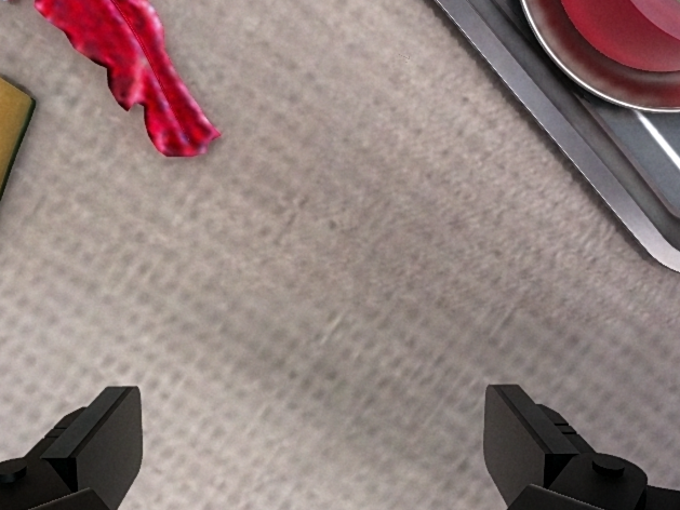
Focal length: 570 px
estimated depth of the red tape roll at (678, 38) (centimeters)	21
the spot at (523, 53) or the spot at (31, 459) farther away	spot at (523, 53)
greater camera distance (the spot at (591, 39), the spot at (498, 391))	spot at (591, 39)
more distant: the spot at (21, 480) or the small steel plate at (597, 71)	small steel plate at (597, 71)
